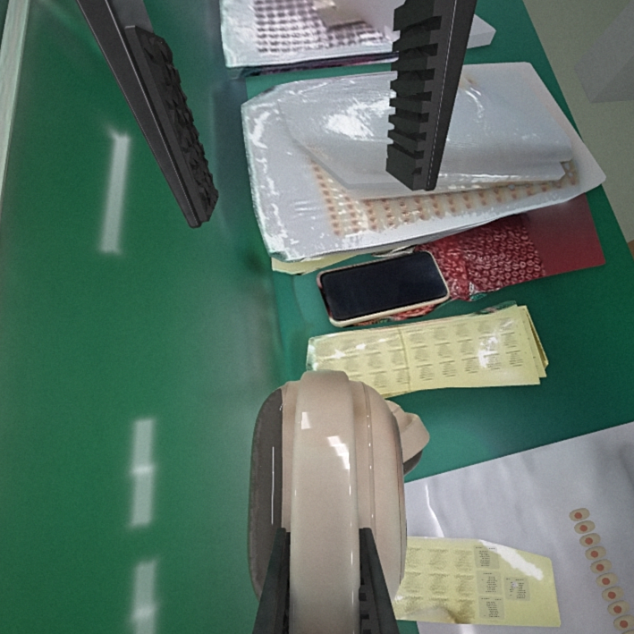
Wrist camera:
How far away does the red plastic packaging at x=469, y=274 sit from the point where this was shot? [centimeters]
39.3 centimeters
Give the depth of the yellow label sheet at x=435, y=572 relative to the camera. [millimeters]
290 millimeters
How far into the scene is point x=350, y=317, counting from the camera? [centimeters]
36.4 centimeters
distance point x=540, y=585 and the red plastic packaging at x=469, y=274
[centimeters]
36.6 centimeters
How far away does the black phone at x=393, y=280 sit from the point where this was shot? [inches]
14.9 inches
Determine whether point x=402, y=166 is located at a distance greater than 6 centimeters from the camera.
yep
